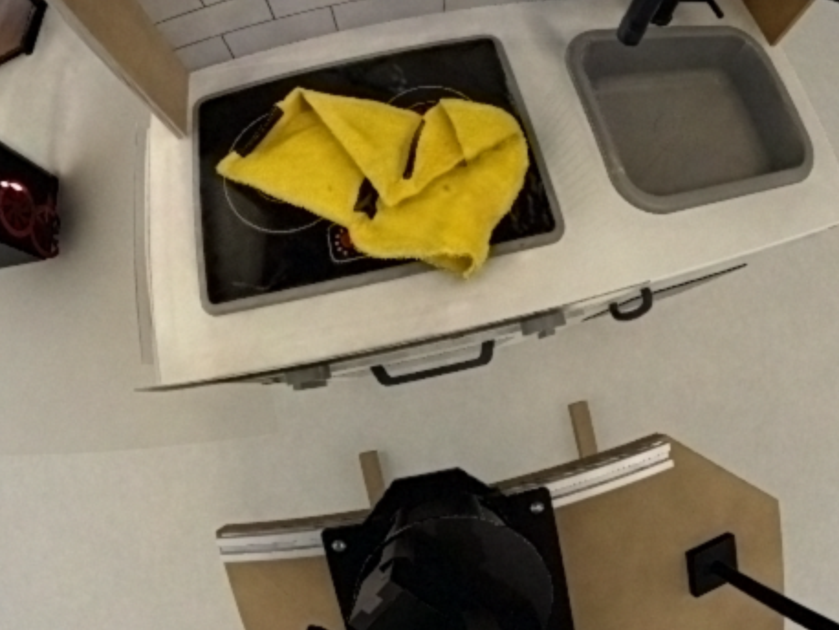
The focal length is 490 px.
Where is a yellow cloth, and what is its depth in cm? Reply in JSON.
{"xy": [317, 169], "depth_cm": 35.0}
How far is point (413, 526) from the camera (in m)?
0.208
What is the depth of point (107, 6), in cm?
25.5
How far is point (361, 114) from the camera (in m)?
0.350
